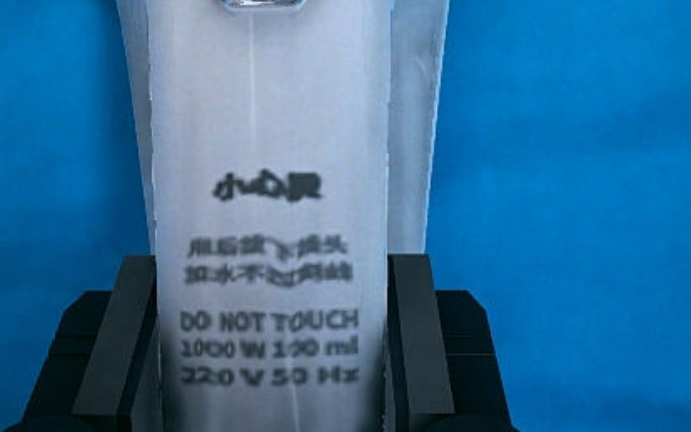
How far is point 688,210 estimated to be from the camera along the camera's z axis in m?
0.227

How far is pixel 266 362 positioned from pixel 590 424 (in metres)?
0.107

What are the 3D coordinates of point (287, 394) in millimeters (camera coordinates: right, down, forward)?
(-7, 21, 132)

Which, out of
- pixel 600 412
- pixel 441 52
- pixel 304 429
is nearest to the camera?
pixel 304 429

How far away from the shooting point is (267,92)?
135 mm

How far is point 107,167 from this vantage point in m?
0.227

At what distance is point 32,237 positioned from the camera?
0.225 metres

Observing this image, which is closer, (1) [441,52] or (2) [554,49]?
(1) [441,52]

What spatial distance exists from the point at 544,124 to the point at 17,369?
11.7 centimetres

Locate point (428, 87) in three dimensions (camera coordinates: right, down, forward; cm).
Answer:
(1.4, -2.2, 19.2)

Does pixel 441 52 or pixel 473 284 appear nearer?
pixel 441 52

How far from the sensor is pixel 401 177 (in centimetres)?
19.0

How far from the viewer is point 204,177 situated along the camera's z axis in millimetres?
136

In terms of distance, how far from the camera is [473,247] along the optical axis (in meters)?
0.227

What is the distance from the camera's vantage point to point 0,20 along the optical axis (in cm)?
22.6

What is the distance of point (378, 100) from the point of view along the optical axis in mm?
142

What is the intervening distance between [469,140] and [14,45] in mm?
93

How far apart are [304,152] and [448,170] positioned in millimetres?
93

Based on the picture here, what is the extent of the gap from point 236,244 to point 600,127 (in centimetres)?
11.6

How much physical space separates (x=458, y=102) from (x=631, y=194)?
3.9 centimetres

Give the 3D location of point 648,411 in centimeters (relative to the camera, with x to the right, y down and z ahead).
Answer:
(6.0, 3.9, 22.3)

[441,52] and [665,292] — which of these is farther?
[665,292]

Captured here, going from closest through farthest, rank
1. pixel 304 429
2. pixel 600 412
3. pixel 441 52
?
pixel 304 429
pixel 441 52
pixel 600 412
